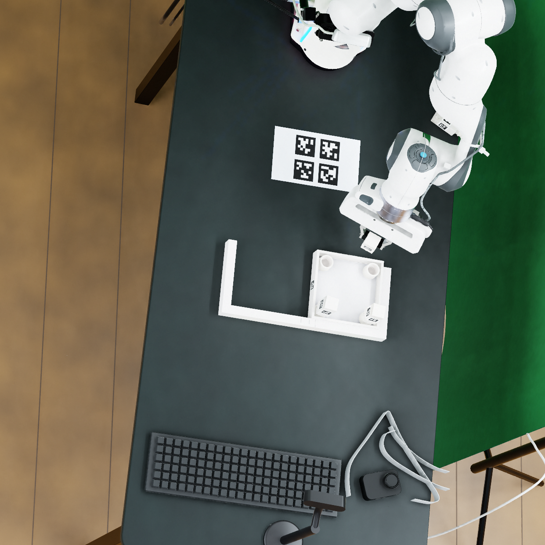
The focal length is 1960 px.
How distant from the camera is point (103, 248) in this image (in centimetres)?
511.9

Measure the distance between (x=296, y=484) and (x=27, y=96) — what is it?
1.43 m

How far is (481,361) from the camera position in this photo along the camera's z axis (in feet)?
16.44

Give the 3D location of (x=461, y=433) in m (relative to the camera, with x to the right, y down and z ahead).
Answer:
(0.488, 0.415, 5.055)

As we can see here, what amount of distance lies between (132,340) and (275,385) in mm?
792

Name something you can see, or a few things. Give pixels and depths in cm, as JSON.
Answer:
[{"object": "white sheet", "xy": [332, 151], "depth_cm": 456.7}, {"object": "keyboard", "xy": [253, 468], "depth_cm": 430.1}, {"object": "strap", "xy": [393, 429], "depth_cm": 441.9}]

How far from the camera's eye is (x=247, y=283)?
14.519 ft

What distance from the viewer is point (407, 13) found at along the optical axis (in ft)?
15.47

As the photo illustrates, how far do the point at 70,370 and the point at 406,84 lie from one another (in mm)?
1144

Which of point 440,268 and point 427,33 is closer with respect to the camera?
point 427,33

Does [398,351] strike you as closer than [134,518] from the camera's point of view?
No

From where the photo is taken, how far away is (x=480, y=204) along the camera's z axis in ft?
17.08

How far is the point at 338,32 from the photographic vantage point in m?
4.30

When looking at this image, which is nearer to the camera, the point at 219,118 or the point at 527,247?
the point at 219,118

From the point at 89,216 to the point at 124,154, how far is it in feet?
0.66

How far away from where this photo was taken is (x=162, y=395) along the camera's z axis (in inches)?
169.39

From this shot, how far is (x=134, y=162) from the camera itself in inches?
204.84

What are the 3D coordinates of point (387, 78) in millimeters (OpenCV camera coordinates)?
(274, -461, 4657)
